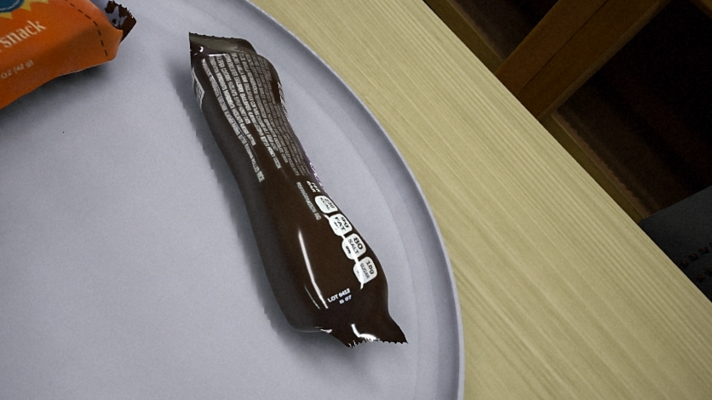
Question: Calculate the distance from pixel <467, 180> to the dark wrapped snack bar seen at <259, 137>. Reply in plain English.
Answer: The estimated distance from the dark wrapped snack bar seen at <259, 137> to pixel <467, 180> is 0.137 meters.

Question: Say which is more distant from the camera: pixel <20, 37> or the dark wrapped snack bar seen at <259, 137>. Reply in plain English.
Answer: Of the pair pixel <20, 37> and the dark wrapped snack bar seen at <259, 137>, the one farther out is the dark wrapped snack bar seen at <259, 137>.

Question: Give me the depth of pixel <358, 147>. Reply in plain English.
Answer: Pixel <358, 147> sits 0.239 meters from the camera.

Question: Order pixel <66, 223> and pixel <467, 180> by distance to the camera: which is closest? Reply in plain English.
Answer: In this photo, of pixel <66, 223> and pixel <467, 180>, the one closer to the camera is pixel <66, 223>.

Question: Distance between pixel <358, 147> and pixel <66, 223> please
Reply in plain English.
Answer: A string stretched from pixel <358, 147> to pixel <66, 223> would measure 0.124 meters.

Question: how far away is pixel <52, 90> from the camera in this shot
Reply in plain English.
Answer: Pixel <52, 90> appears at a camera distance of 0.176 meters.

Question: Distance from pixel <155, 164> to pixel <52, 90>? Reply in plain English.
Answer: Taking depth into account, pixel <52, 90> and pixel <155, 164> are 0.040 meters apart.

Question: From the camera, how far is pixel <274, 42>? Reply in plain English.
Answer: The distance between the camera and pixel <274, 42> comes out to 0.249 meters.

